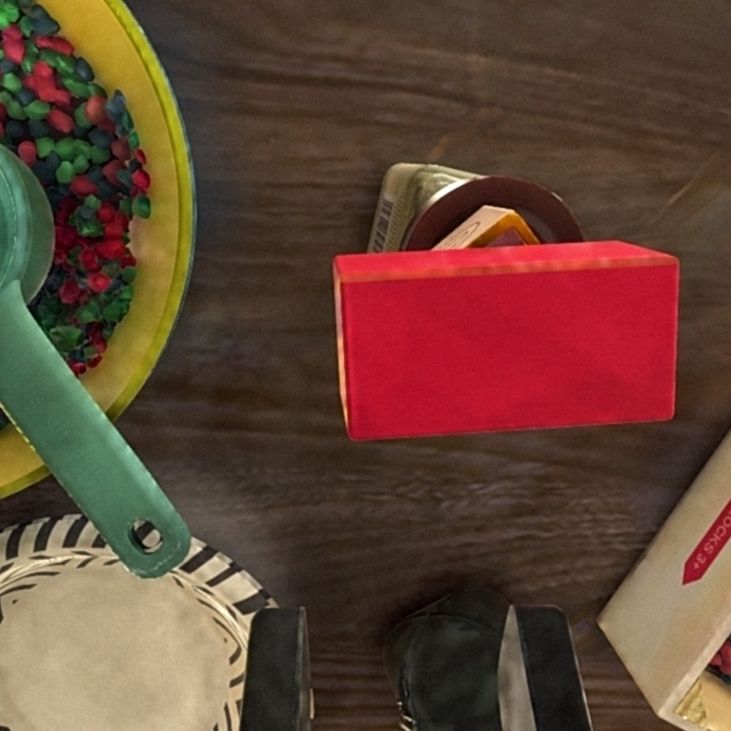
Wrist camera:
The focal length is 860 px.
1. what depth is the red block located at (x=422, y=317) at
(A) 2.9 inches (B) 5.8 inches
(B) 5.8 inches
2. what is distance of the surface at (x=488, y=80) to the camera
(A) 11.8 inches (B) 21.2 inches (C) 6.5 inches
(A) 11.8 inches
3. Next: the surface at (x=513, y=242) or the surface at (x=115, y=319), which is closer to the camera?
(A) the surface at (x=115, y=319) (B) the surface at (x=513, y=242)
(B) the surface at (x=513, y=242)
